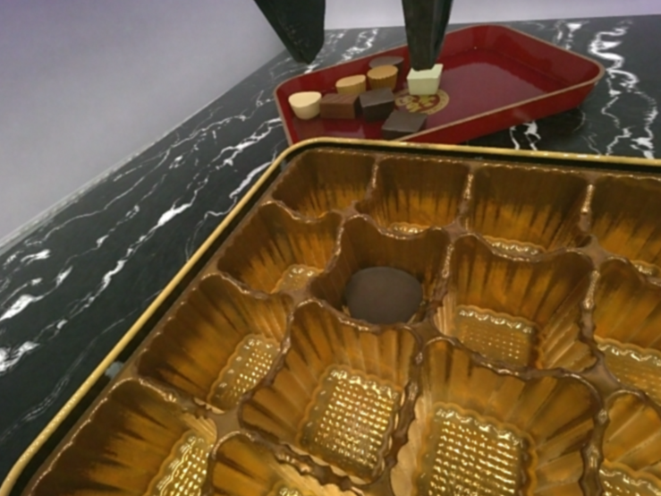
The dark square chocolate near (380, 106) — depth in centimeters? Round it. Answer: 28
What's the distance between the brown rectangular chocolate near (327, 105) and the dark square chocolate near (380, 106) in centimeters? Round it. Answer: 5
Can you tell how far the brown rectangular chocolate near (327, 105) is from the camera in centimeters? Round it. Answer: 30
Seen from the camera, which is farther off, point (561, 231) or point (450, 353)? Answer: point (561, 231)
